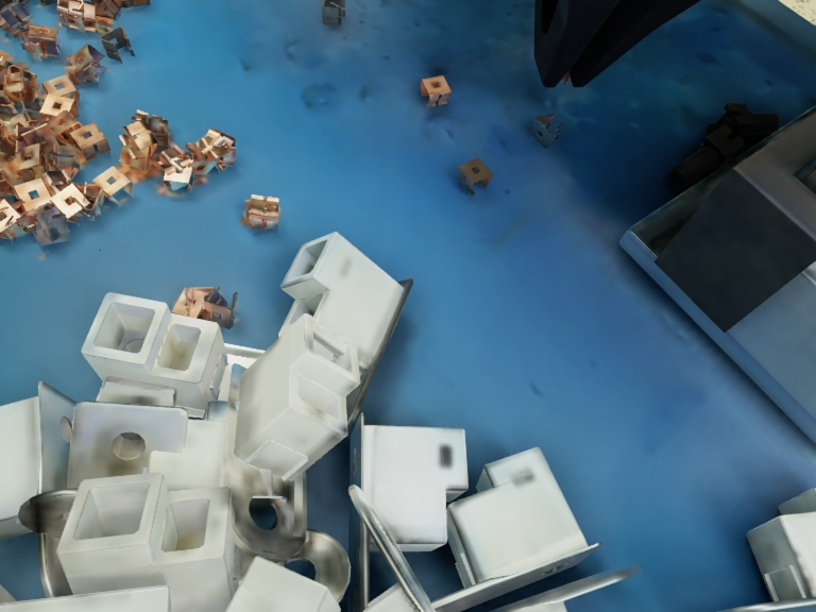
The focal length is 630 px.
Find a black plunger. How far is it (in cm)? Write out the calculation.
Pixel: (721, 152)
Edge pixels: (677, 186), (729, 139)
Apparent span = sqrt((729 - 677)^2 + (186 - 139)^2) = 70 px
Physical span ≈ 2.0 cm
Distance = focal length * physical span / apparent span = 630 * 2.0 / 70 = 18.0 cm
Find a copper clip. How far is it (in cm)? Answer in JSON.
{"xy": [78, 136], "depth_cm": 17.5}
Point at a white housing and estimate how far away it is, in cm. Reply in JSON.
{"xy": [318, 287], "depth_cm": 13.9}
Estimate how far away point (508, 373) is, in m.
0.161
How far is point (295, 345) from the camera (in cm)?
12.9
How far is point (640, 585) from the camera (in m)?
0.140
